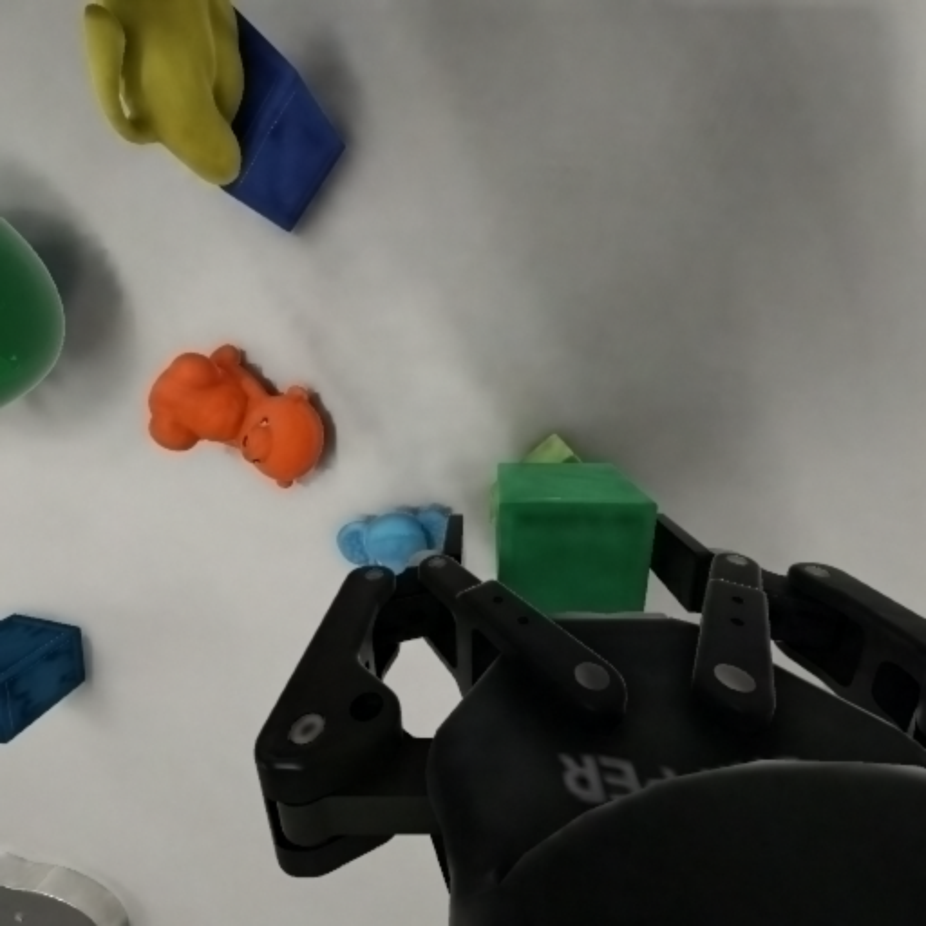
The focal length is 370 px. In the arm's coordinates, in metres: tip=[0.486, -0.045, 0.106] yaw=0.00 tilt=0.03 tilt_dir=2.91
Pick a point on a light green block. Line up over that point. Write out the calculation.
Light green block: at (547, 454)
Where the gripper would land: (542, 508)
Gap right in the picture ~ 0.006 m
Gap up in the picture ~ 0.021 m
Picture right, in the arm's axes = (cos(yaw), sin(yaw)) = (cos(0.00), sin(0.00)) = (1.000, 0.000)
Picture up, in the arm's axes = (-sin(yaw), cos(yaw)) = (0.000, 1.000)
Move = gap right * picture right + gap up * picture up = 0.006 * (1.000, 0.000) + 0.021 * (0.000, 1.000) = (0.006, 0.021) m
Goal = tip + move = (0.486, -0.045) + (0.006, 0.021) = (0.492, -0.024) m
Length of the move = sqrt(0.006**2 + 0.021**2) = 0.022 m
Lined up before moving (within 0.02 m)? 0.022 >= 0.02, so no
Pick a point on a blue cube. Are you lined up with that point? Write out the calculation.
Blue cube: at (283, 170)
Where the gripper would land: (542, 508)
Gap right in the picture ~ -0.122 m
Gap up in the picture ~ 0.160 m
Picture right, in the arm's axes = (cos(yaw), sin(yaw)) = (cos(0.00), sin(0.00)) = (1.000, 0.000)
Picture up, in the arm's axes = (-sin(yaw), cos(yaw)) = (0.000, 1.000)
Move = gap right * picture right + gap up * picture up = -0.122 * (1.000, 0.000) + 0.160 * (0.000, 1.000) = (-0.122, 0.160) m
Goal = tip + move = (0.486, -0.045) + (-0.122, 0.160) = (0.364, 0.115) m
Length of the move = sqrt((-0.122)**2 + 0.160**2) = 0.201 m
Lined up (within 0.02 m)? 0.201 >= 0.02, so no
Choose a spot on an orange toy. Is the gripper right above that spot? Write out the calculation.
Orange toy: at (203, 402)
Where the gripper would land: (542, 508)
Gap right in the picture ~ -0.176 m
Gap up in the picture ~ 0.054 m
Picture right, in the arm's axes = (cos(yaw), sin(yaw)) = (cos(0.00), sin(0.00)) = (1.000, 0.000)
Picture up, in the arm's axes = (-sin(yaw), cos(yaw)) = (0.000, 1.000)
Move = gap right * picture right + gap up * picture up = -0.176 * (1.000, 0.000) + 0.054 * (0.000, 1.000) = (-0.176, 0.054) m
Goal = tip + move = (0.486, -0.045) + (-0.176, 0.054) = (0.310, 0.009) m
Length of the move = sqrt((-0.176)**2 + 0.054**2) = 0.184 m
Lined up (within 0.02 m)? 0.184 >= 0.02, so no
